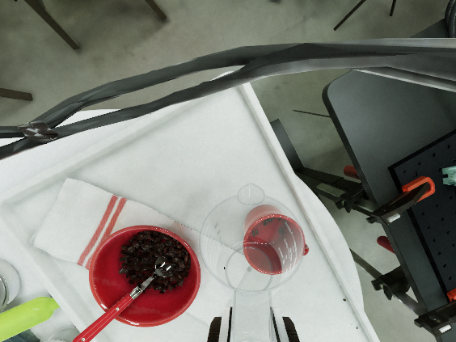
<question>does the gripper need to shift left to line up with the red bowl at x=145, y=312
Options: No | Yes</question>
<answer>Yes</answer>
<question>How far from the camera would you say the green bottle at x=28, y=316 is?
Options: 197 mm | 340 mm</question>
<answer>340 mm</answer>
<question>What distance separates the red bowl at x=145, y=312 from the camera?
Options: 340 mm | 597 mm</question>
<answer>340 mm</answer>
